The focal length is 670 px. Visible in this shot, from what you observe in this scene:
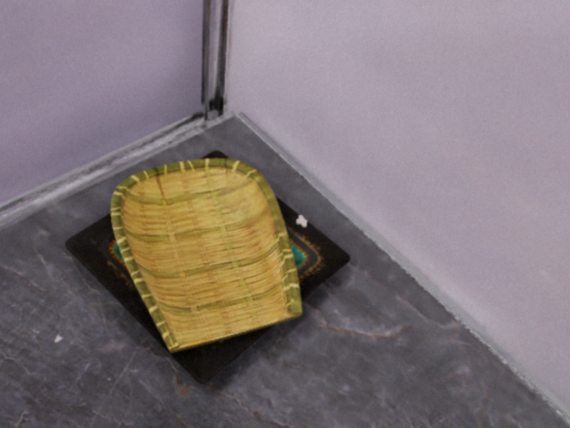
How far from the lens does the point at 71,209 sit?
725 millimetres

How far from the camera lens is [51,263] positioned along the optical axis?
678mm

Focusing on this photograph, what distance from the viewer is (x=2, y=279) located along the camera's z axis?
659 mm

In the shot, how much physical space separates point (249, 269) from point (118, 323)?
13.8 centimetres

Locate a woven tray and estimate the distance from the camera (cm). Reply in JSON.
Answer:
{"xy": [202, 277], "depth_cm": 66.6}

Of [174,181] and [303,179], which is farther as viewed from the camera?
[303,179]

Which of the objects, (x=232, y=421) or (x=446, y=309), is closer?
(x=232, y=421)

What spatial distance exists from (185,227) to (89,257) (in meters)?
0.102

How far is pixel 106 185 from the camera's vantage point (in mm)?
752

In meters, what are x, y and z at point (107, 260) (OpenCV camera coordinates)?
(-0.174, 0.046, 0.660)

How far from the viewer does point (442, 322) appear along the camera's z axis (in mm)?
691

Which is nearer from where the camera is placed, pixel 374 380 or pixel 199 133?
pixel 374 380

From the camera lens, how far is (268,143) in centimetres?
85.1

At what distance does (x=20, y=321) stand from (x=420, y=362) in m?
0.385

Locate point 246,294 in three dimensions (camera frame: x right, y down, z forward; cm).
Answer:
(-3.8, 7.9, 65.6)

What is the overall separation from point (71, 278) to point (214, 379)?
0.179 m

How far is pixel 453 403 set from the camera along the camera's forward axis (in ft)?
2.082

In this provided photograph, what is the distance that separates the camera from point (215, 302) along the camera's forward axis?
647 millimetres
